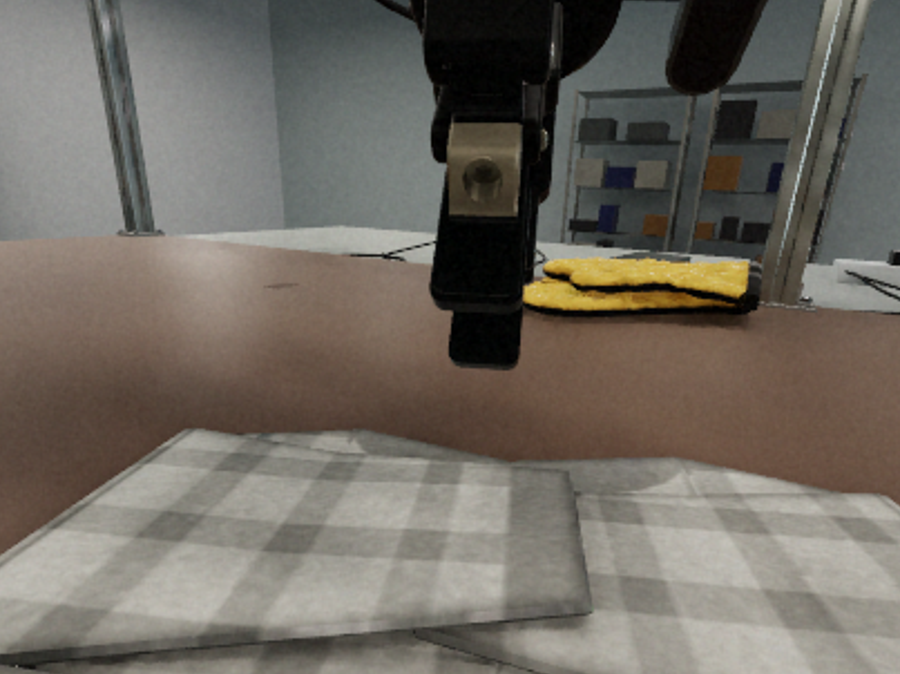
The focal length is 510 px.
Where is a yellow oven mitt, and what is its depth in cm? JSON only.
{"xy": [740, 275], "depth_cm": 50.1}
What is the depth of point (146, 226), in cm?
107.7
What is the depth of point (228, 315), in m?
0.450
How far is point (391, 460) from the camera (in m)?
0.197
